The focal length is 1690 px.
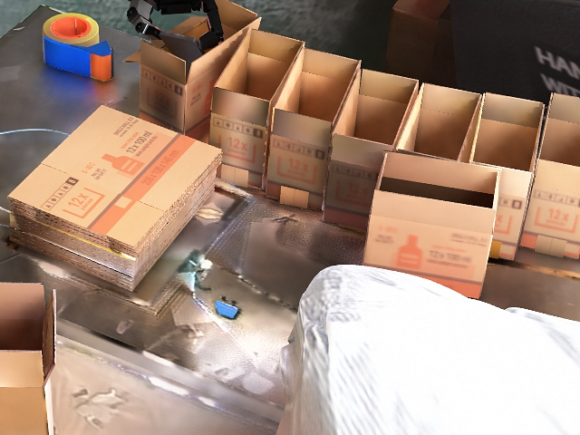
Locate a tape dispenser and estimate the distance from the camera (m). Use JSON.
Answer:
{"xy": [79, 33], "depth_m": 3.427}

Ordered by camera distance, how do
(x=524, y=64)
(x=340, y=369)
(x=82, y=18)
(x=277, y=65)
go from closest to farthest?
(x=340, y=369) < (x=277, y=65) < (x=82, y=18) < (x=524, y=64)

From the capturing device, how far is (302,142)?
3.01 m

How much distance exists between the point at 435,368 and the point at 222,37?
1.05 metres

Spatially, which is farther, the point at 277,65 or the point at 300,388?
the point at 277,65

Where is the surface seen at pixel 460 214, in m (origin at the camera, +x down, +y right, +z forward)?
(-0.005, 0.285, 2.829)

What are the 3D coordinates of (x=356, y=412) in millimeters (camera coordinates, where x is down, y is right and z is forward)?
(266, 91, 2304)

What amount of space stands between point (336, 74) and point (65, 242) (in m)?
0.61

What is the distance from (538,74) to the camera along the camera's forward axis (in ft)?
12.02

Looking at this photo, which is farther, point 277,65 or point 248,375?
point 277,65

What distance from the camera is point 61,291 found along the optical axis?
2880 mm

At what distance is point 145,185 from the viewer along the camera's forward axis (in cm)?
296.0

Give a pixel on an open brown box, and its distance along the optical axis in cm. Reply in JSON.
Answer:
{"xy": [517, 134], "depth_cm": 310.8}

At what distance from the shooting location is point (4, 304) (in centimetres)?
252.8

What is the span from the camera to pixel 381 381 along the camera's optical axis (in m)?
2.31

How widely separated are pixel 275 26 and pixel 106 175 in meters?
2.07

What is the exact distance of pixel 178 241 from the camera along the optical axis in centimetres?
300.1

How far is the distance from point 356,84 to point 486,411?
3.229 ft

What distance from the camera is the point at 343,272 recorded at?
252.5cm
